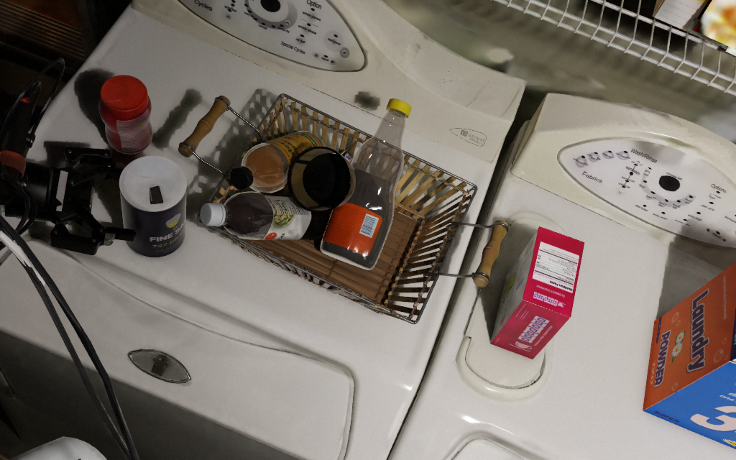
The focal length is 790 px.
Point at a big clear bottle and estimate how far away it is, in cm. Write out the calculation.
Pixel: (353, 231)
Endpoints: (345, 262), (401, 111)
Apparent size = √((401 − 345)² + (262 − 111)²) = 161 px
Real size ≈ 23.3 cm
Depth = focal length × real size / apparent size = 790 × 23.3 / 161 = 114.3 cm
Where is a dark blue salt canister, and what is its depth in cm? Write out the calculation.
Pixel: (145, 212)
Endpoints: (121, 207), (186, 207)
Apparent size = 186 − 121 = 65 px
Real size ≈ 8.2 cm
Depth = focal length × real size / apparent size = 790 × 8.2 / 65 = 99.7 cm
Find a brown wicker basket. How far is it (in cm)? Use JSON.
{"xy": [379, 288], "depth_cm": 116.0}
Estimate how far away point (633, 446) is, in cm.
112.6
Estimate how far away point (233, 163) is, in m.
1.108
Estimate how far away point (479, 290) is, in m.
1.199
